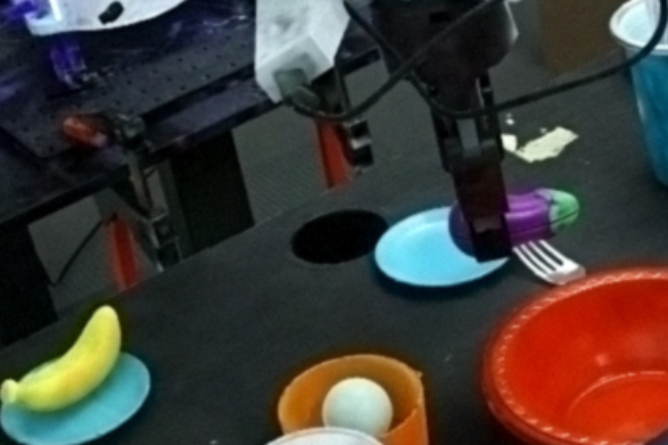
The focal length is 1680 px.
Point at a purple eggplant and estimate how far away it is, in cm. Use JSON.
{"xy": [546, 204], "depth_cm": 98.3}
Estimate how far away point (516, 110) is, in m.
1.332
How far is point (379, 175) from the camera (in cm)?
128.4
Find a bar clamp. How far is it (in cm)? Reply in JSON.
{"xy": [158, 231], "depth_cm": 136.0}
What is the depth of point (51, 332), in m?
1.182
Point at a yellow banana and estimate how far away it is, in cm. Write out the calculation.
Position in the image: (73, 380)
Edges: (23, 405), (120, 330)
Span in the image = √((120 - 23)² + (405 - 330)²) = 123 px
Physical span ≈ 8.2 cm
Distance = focal length × physical span / span in the image = 1680 × 8.2 / 123 = 112.0 cm
